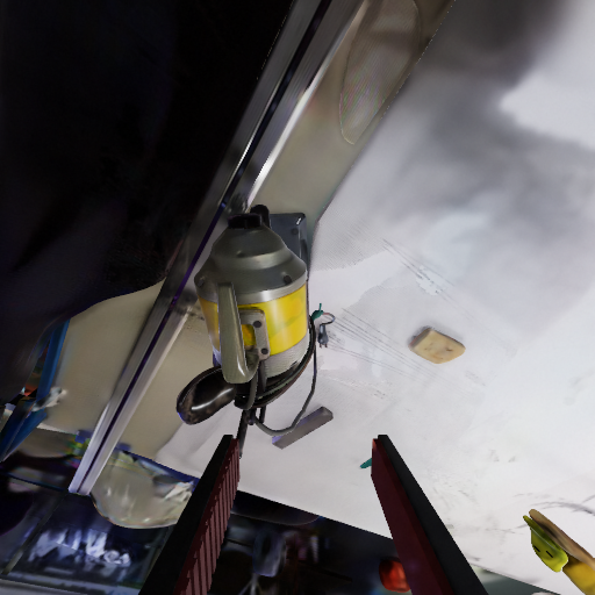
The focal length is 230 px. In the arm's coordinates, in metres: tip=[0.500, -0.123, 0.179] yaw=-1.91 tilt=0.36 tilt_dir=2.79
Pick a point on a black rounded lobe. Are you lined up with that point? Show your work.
Black rounded lobe: pixel (215, 392)
Spot straight below the gripper: (302, 316)
Error right in the image ≈ -0.072 m
Error up in the image ≈ -0.036 m
Image right, in the arm's axes = (cos(yaw), sin(yaw)) = (cos(-1.91), sin(-1.91)) = (-0.333, -0.943)
Image up, in the arm's axes = (-sin(yaw), cos(yaw)) = (0.943, -0.333)
Move = error right × image right + error up × image up = -0.072 × (-0.333, -0.943) + (-0.036) × (0.943, -0.333) = (-0.010, 0.080) m
Goal = tip + move = (0.500, -0.123) + (-0.010, 0.080) = (0.490, -0.043) m
Length of the move = √((-0.010)² + 0.080²) = 0.081 m
Lined up (within 0.02 m)? 0.081 ≥ 0.02, so no
